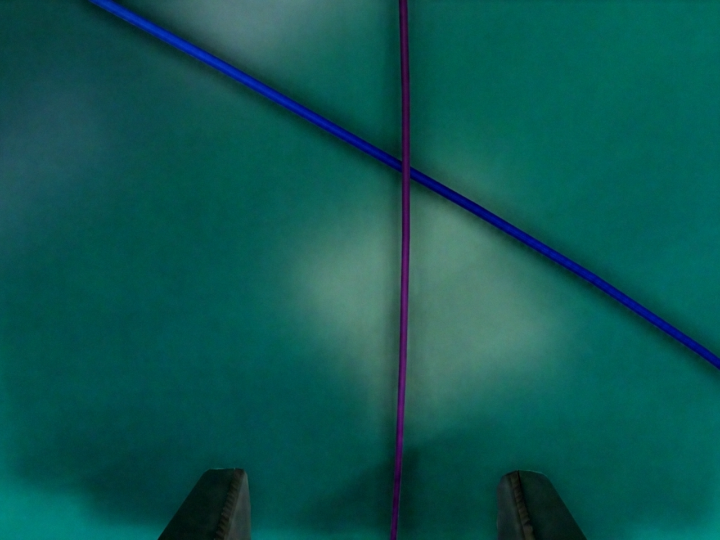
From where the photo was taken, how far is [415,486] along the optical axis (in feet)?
0.406

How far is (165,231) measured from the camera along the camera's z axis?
0.111m

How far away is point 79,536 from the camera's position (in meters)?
0.130

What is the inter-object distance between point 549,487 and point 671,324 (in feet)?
0.101

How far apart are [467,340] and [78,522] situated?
0.066 meters

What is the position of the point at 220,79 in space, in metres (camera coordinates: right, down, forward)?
(-0.017, -0.023, 0.103)

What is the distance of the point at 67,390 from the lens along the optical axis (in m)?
0.120

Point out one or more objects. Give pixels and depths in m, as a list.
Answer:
- blue strand (199, 54): 0.099 m
- purple strand (404, 5): 0.096 m

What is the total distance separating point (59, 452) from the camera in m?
0.124

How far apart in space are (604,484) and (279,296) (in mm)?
54

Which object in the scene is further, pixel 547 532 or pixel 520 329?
pixel 520 329

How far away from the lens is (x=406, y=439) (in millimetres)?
121

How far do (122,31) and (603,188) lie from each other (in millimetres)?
62

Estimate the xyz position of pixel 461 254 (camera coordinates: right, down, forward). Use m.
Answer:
(0.013, -0.002, 0.110)

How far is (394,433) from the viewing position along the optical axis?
12.1 cm

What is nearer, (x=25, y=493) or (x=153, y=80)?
(x=153, y=80)

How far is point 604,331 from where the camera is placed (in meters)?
0.113
